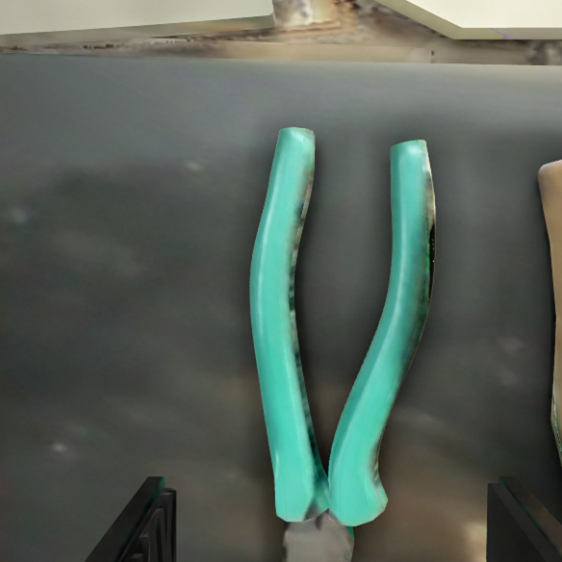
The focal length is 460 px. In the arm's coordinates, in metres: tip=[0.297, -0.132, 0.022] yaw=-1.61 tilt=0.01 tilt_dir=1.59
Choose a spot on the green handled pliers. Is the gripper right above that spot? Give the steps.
Green handled pliers: pixel (302, 474)
Going straight down, the gripper lands at: (325, 427)
Error right in the picture ≈ -0.008 m
Error up in the picture ≈ -0.007 m
Picture right, in the arm's axes = (cos(yaw), sin(yaw)) = (cos(-1.61), sin(-1.61)) = (-0.039, -0.999)
Picture up, in the arm's axes = (-sin(yaw), cos(yaw)) = (0.999, -0.039)
Move = error right × picture right + error up × picture up = -0.008 × (-0.039, -0.999) + (-0.007) × (0.999, -0.039) = (-0.007, 0.008) m
Target = tip + move = (0.297, -0.132) + (-0.007, 0.008) = (0.290, -0.124) m
Distance to move = √((-0.007)² + 0.008²) = 0.011 m
Lined up (within 0.02 m)? 0.011 < 0.02, so yes
